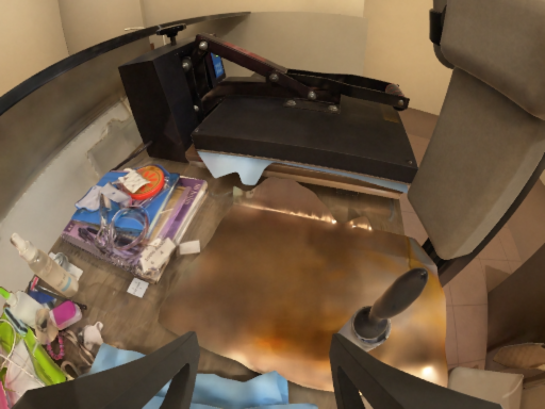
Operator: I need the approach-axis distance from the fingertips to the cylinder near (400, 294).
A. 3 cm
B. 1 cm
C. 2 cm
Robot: A.
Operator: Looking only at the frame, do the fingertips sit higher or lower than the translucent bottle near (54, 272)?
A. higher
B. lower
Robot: B.
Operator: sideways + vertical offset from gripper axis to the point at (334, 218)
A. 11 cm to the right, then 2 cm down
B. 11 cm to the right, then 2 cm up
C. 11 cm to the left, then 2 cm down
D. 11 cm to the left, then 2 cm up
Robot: A.
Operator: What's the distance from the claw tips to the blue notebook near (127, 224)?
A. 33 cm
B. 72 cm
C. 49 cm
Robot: A.
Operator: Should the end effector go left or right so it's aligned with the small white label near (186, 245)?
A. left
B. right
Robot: A.
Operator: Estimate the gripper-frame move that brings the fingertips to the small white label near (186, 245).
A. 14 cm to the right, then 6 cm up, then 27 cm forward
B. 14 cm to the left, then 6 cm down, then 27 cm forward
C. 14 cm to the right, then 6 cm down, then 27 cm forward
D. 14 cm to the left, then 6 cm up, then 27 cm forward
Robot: B.
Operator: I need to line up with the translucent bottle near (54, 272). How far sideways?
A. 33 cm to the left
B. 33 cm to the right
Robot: A.
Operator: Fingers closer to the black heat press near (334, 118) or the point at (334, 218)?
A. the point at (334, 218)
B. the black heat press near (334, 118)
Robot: A.
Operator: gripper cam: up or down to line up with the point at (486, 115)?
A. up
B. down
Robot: A.
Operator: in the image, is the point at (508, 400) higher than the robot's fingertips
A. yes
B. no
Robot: B.
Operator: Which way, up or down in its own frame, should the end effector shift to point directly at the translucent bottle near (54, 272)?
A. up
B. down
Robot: B.
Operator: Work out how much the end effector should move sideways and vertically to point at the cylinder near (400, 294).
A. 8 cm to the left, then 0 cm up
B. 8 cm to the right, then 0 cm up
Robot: B.
